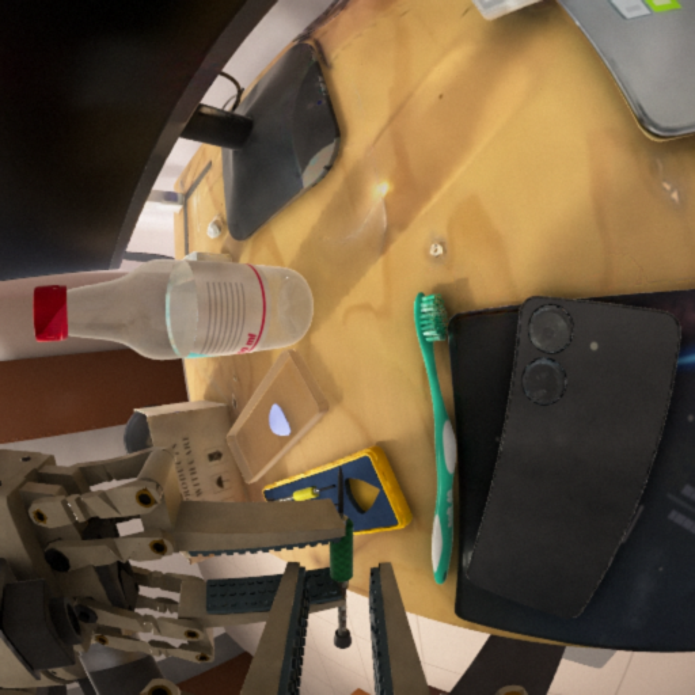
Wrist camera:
### Determine the left-right offset of point (255,363) from the fingertips.
[A] right 3.4 inches [B] left 3.4 inches
[B] left 3.4 inches

### What left/right and up/down correction puts the clear bottle seen at (182,296) dead ahead of the jaws?
[A] left 3.6 inches, down 4.1 inches [B] right 3.6 inches, down 4.1 inches [C] left 3.6 inches, up 4.1 inches [D] right 3.6 inches, up 4.1 inches
[C] left 3.6 inches, up 4.1 inches

### In the direction the fingers point, how far is the clear bottle seen at (182,296) ahead of the jaws?
[A] 7.9 inches [B] 11.6 inches [C] 5.3 inches [D] 3.6 inches
[D] 3.6 inches

